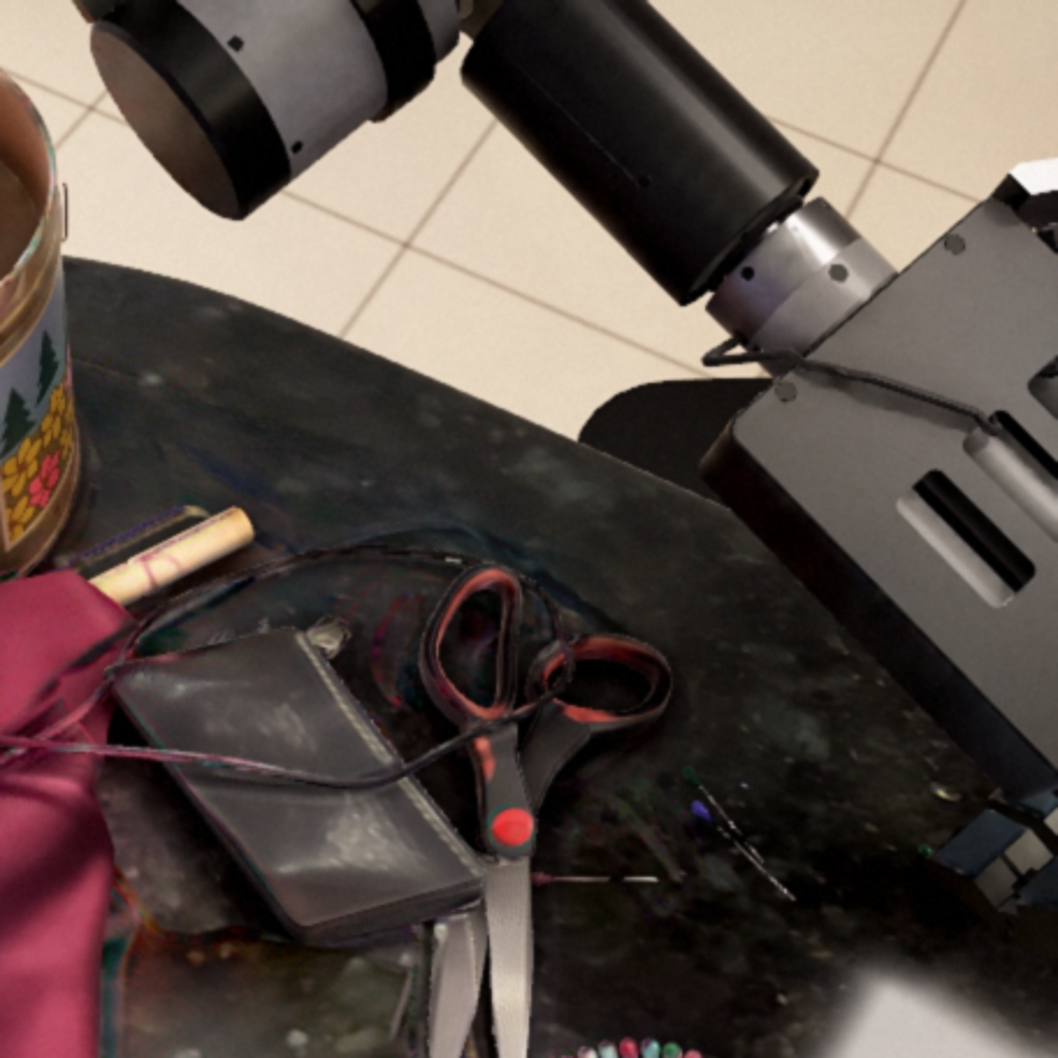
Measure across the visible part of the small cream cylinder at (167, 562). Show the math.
Actual span ~ 5.5 cm
Endpoints: (105, 593), (249, 522)
Span in the image = sqrt((249 - 105)**2 + (593 - 522)**2) = 161 px
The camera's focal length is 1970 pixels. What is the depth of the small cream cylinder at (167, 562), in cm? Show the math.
Distance from the camera = focal length * actual span / span in the image = 1970 * 5.5 / 161 = 67.3 cm
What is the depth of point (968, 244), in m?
0.51
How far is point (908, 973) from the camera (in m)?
0.60
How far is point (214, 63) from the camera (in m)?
0.50
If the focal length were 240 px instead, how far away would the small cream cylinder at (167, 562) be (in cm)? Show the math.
Distance from the camera = focal length * actual span / span in the image = 240 * 5.5 / 161 = 8.2 cm
